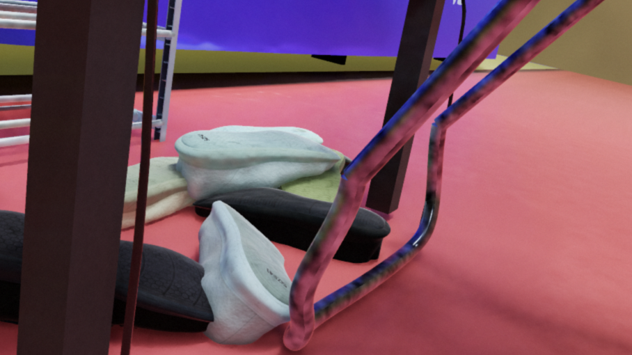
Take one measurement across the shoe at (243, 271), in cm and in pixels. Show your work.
Physical size ≈ 8.5 cm
Edge pixels: (204, 274), (285, 269)
Apparent size = √((285 − 204)² + (274 − 269)²) = 81 px
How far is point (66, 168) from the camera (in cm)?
38.9
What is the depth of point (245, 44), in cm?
185.2
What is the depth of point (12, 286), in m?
0.508
